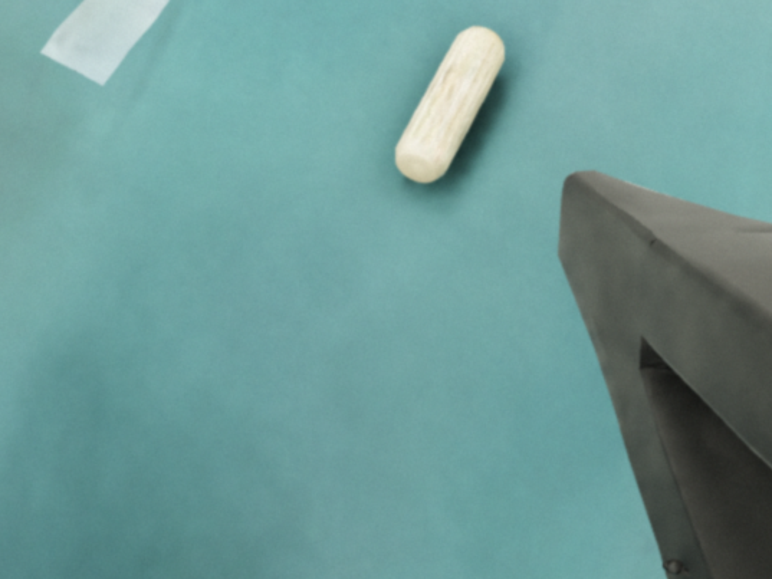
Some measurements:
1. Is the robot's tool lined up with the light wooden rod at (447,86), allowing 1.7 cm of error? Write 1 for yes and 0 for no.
0
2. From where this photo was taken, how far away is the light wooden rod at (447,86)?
22.0 cm
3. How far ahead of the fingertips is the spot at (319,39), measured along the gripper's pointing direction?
6.7 cm
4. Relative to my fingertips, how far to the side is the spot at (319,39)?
1.4 cm right
